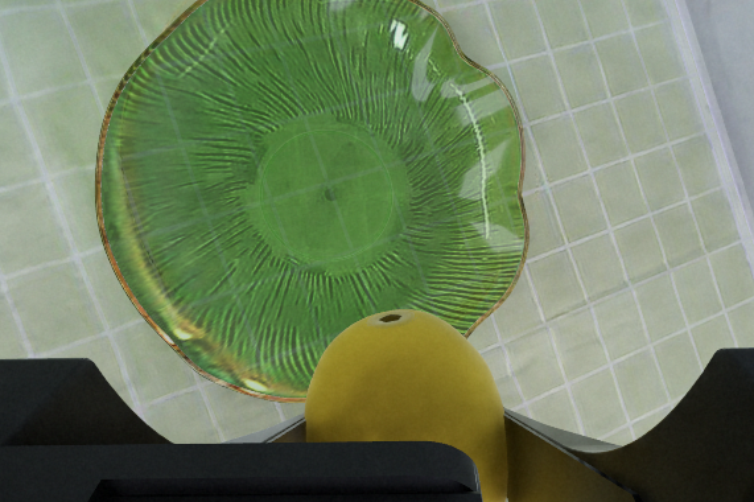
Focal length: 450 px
**If the end effector travels 100 mm straight along where it's pointed, does it stop short of the green plate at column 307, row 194?**
yes

**Can you confirm the jaws are lined up with the green plate to within 28 mm?**
no

